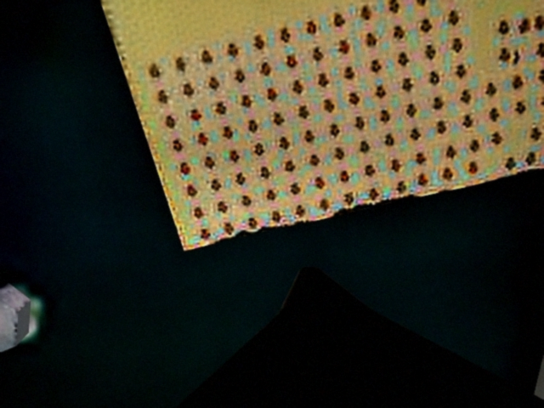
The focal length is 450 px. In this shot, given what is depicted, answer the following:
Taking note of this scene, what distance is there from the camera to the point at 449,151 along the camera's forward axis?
5.53 inches

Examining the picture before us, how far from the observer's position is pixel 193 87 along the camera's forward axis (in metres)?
0.135

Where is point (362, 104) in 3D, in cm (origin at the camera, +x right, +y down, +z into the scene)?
(2.8, -3.1, 13.6)

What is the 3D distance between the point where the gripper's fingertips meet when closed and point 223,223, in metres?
0.051

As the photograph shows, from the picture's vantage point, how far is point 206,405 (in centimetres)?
4.0

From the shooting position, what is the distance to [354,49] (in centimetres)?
13.2

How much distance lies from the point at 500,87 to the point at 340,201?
5.9 centimetres

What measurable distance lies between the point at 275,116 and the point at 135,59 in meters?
0.045

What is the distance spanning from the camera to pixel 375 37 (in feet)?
0.430

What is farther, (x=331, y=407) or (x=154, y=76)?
(x=154, y=76)

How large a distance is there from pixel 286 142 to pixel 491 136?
64 mm

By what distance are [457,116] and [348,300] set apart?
0.089m

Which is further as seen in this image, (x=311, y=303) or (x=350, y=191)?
(x=350, y=191)

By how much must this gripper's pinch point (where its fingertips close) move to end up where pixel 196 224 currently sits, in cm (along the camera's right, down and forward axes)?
(-3.3, -1.3, 4.2)

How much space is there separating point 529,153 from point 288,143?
0.076 m

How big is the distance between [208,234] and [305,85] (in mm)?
57

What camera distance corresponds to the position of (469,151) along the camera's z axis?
140 mm

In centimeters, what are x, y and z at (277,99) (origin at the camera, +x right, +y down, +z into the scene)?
(0.2, -3.2, 13.6)

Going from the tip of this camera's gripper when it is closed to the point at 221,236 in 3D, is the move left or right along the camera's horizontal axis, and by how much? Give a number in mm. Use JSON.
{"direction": "left", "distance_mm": 25}

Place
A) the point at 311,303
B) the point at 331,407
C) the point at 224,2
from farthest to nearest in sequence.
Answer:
the point at 224,2 → the point at 311,303 → the point at 331,407

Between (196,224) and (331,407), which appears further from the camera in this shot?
(196,224)

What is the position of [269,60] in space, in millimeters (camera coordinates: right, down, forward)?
(-1, -43, 133)

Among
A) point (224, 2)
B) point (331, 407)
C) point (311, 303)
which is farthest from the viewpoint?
point (224, 2)

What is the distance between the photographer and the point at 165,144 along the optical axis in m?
0.139

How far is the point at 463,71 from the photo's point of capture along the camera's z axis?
0.134m

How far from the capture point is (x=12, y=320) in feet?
0.478

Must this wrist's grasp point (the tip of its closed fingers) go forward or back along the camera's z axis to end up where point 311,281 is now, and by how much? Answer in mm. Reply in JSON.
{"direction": "back", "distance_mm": 19}
